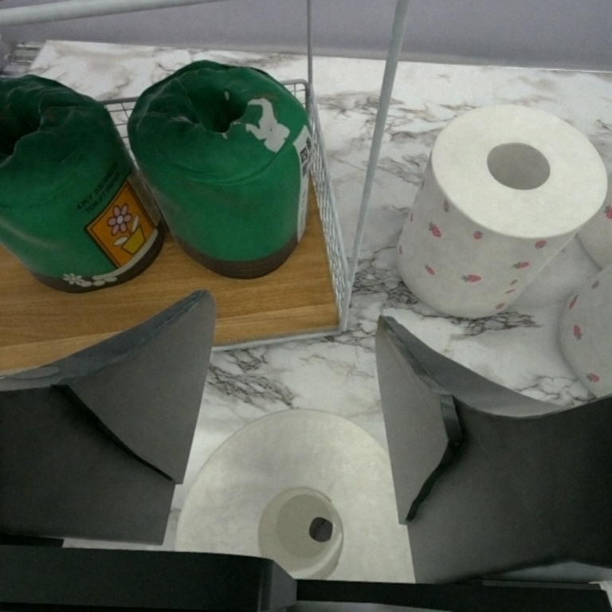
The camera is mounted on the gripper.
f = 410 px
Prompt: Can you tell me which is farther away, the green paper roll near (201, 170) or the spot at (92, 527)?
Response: the green paper roll near (201, 170)

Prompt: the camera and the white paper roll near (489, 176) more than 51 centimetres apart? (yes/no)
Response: no

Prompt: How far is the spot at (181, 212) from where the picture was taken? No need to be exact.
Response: 28 centimetres

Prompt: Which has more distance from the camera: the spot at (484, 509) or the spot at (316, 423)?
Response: the spot at (316, 423)

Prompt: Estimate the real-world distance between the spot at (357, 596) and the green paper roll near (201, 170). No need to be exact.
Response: 23 centimetres

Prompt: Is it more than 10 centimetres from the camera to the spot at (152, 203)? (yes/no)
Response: yes

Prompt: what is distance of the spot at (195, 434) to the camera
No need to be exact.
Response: 30 centimetres

